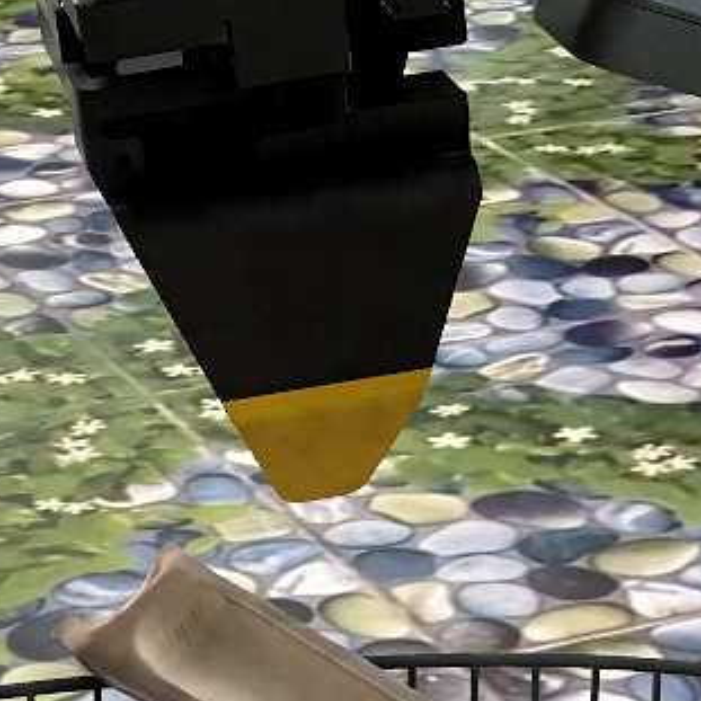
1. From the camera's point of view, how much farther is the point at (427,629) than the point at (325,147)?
Approximately 0.93 m.
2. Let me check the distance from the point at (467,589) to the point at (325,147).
Approximately 0.99 m.
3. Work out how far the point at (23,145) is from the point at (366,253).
Approximately 1.78 m.
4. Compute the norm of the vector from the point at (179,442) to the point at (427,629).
Approximately 0.29 m.
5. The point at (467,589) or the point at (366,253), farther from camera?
The point at (467,589).
